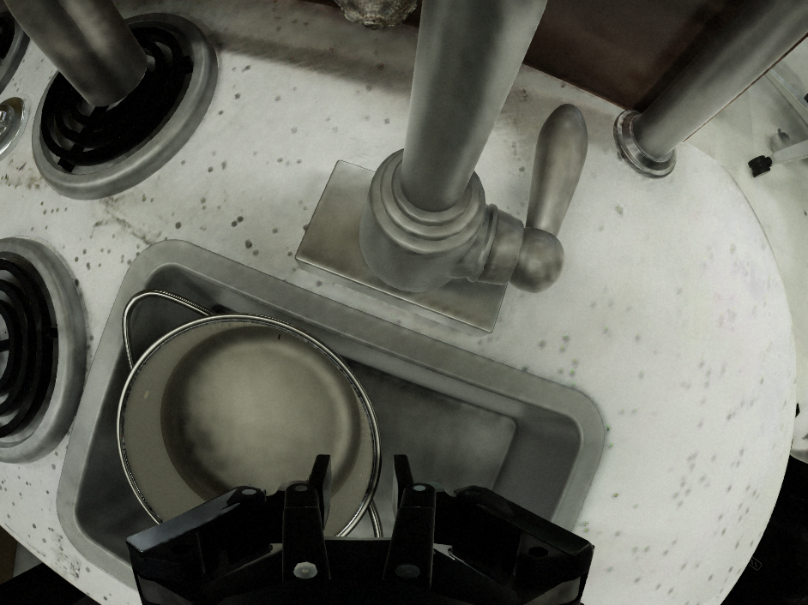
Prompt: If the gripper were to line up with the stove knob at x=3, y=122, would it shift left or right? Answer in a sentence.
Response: It's left for the stove knob at x=3, y=122.

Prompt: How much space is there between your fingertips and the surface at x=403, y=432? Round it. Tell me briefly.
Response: 6 centimeters away.

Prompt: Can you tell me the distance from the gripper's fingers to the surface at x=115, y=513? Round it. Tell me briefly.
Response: 15 centimeters in a straight line.

